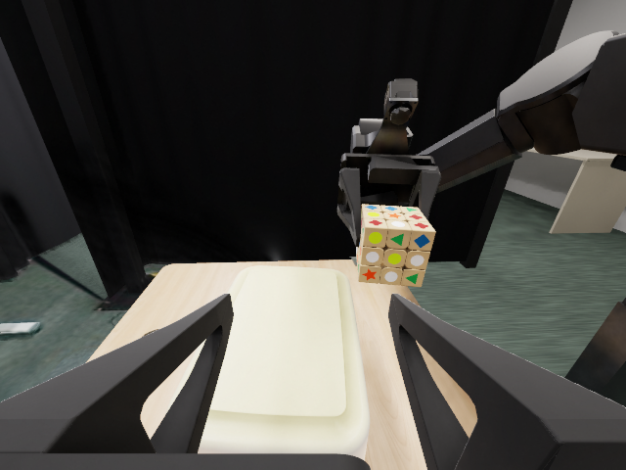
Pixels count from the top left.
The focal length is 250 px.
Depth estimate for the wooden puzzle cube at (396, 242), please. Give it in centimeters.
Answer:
21.1
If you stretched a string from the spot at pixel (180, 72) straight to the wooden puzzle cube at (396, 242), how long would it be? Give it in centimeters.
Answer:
152.4
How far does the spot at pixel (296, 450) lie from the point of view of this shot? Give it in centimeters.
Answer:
18.5
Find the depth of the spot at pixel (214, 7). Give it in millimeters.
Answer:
1159
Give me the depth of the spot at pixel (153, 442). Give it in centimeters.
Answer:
8.3
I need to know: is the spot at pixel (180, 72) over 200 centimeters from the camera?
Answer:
No.
